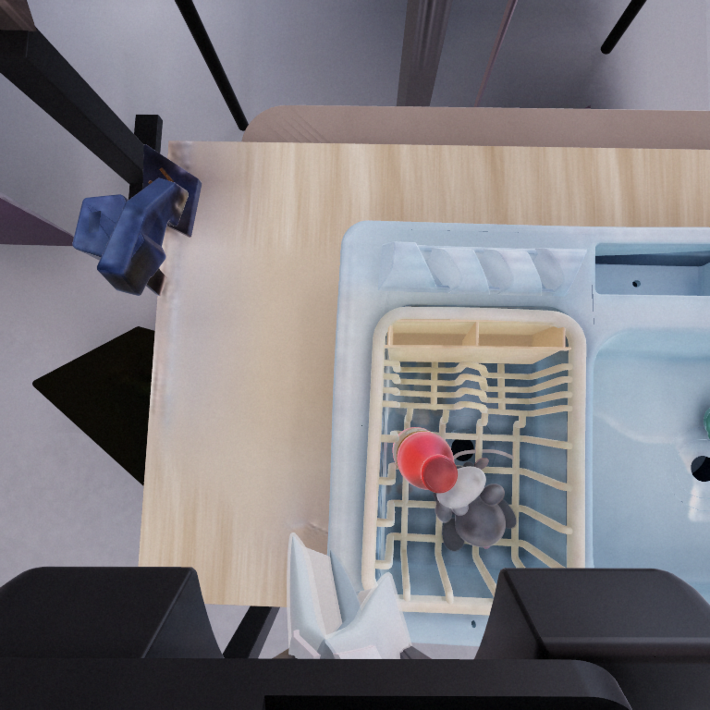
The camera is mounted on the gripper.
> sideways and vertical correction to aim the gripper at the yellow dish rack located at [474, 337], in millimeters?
76 right, then 56 up
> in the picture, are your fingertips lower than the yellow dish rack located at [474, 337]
yes
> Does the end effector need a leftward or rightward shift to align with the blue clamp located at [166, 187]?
left
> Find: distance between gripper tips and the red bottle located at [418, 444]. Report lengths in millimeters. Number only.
128
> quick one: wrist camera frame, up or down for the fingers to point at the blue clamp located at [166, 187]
up
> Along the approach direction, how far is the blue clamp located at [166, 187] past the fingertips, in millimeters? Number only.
256
